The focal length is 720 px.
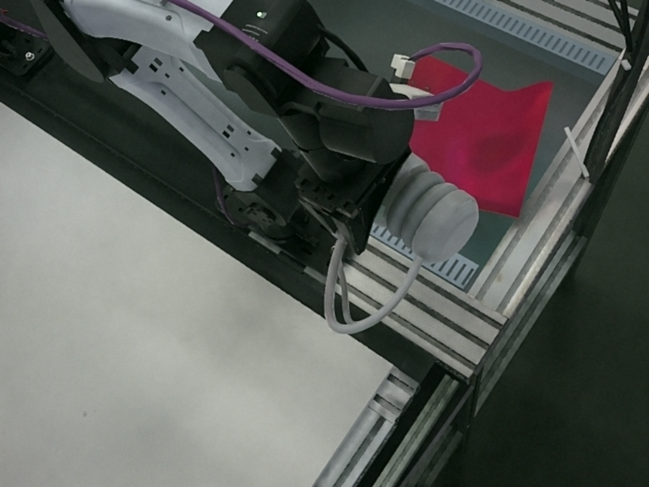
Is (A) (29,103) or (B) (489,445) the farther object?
(B) (489,445)

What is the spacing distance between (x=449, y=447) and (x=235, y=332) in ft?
2.23

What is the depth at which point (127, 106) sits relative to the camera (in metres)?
1.10

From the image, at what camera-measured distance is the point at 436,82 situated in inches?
40.13

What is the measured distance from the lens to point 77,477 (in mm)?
888

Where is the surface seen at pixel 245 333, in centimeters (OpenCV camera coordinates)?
(-10.2, 11.6, 92.7)

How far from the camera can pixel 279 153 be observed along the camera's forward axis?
2.735 feet

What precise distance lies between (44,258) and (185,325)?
24.2cm

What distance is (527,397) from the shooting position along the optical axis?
68.52 inches

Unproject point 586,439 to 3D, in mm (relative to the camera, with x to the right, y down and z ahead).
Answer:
(610, 456, 1684)

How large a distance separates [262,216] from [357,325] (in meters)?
0.21

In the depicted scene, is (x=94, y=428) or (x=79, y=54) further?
(x=94, y=428)

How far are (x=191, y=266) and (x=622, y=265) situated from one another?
1.27 metres

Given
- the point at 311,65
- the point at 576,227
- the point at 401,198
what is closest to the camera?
the point at 311,65

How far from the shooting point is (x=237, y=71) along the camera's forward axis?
55.4cm

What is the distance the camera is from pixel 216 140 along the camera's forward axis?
79.2cm

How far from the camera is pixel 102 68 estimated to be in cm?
72.0

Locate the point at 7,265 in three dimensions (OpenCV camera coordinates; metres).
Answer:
(-0.450, 0.031, 1.023)

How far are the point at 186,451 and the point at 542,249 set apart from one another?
1.669 feet

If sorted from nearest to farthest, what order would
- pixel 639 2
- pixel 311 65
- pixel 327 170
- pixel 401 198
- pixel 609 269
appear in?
pixel 311 65
pixel 327 170
pixel 401 198
pixel 609 269
pixel 639 2

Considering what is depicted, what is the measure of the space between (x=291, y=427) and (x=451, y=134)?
43.9 centimetres

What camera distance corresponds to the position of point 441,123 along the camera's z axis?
3.252 ft
